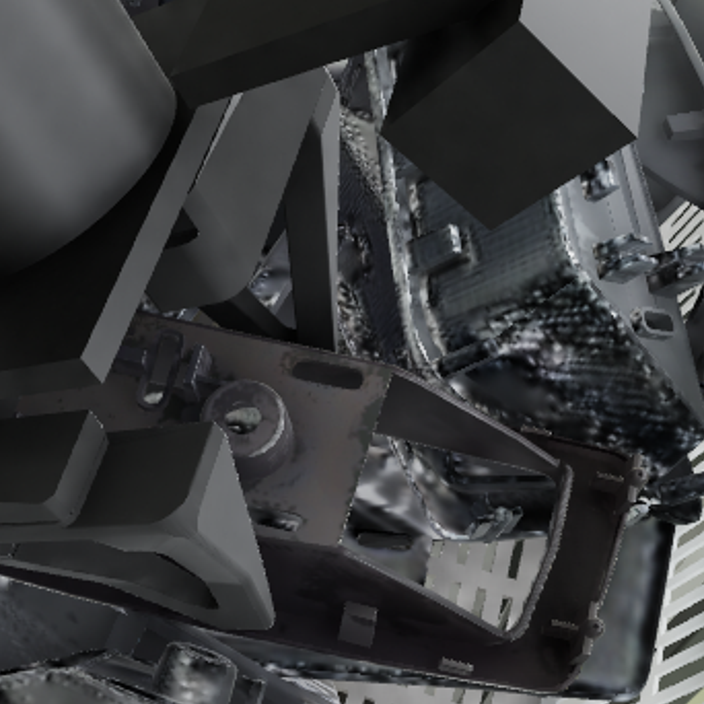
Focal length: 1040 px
What is the depth value of the spot at pixel (571, 511)? (in centimeters) Leave out the unit.
26.4
depth of the spot at pixel (567, 248) relative to the spot at pixel (542, 99), how much more
(in centimeters) Leave out the unit.
11.9
Find the distance between the spot at pixel (567, 248) and the spot at pixel (71, 408). (in centimeters) Leave out the unit.
12.2
How far is the spot at pixel (571, 511) located from the spot at pixel (470, 373)? (in centimeters) Leave out the unit.
4.4
What distance separates the spot at pixel (71, 408) from the camera? (in centimeters) Leave out the unit.
23.5
Tell me if the spot at pixel (315, 297) is beyond 50 cm from the camera.
no
What's nearer the camera in this picture, the spot at pixel (470, 373) or the spot at pixel (328, 585)?
spot at pixel (328, 585)
